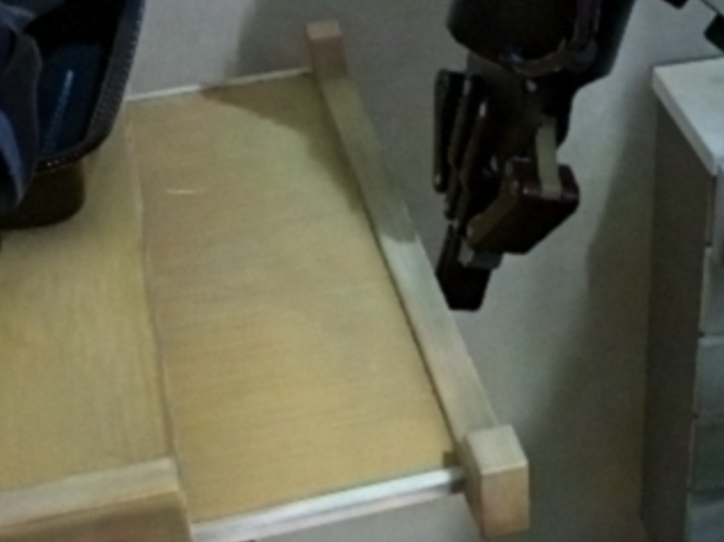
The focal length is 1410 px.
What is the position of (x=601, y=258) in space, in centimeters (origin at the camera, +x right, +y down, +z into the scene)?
(18.1, -1.0, 106.2)

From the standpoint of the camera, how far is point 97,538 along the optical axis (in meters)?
0.49

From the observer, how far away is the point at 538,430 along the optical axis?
1.16 meters

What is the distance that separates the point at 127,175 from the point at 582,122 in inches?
16.79

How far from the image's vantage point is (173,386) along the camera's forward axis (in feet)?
1.97

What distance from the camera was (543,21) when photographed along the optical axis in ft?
1.83

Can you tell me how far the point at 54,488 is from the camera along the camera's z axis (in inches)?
19.23

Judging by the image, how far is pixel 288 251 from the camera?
2.212 ft

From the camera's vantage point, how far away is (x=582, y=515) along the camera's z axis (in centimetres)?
122.1

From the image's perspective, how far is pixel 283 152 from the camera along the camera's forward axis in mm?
748

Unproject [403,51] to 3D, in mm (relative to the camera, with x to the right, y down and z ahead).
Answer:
(28, -144, 941)

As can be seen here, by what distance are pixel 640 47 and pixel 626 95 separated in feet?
0.12

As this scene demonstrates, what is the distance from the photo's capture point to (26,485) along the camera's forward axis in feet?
1.61

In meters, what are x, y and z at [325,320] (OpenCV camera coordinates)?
(-0.016, 0.022, 0.628)
